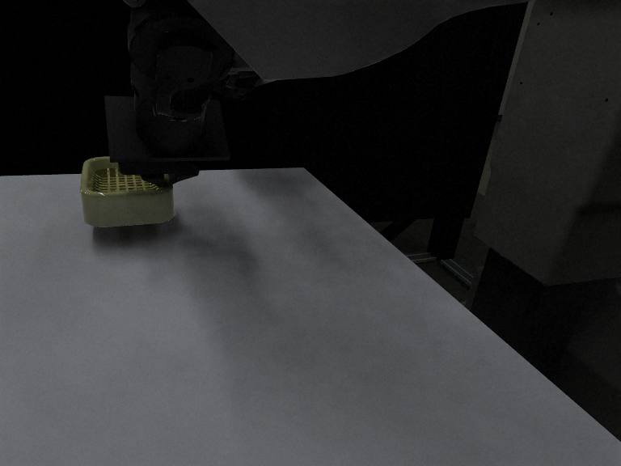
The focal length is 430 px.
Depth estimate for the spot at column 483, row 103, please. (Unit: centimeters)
148.5 cm

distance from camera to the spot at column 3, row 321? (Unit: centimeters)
32.0 cm

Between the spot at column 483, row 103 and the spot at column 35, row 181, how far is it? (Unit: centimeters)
137.9 cm

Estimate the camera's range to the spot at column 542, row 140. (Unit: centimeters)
58.8 cm

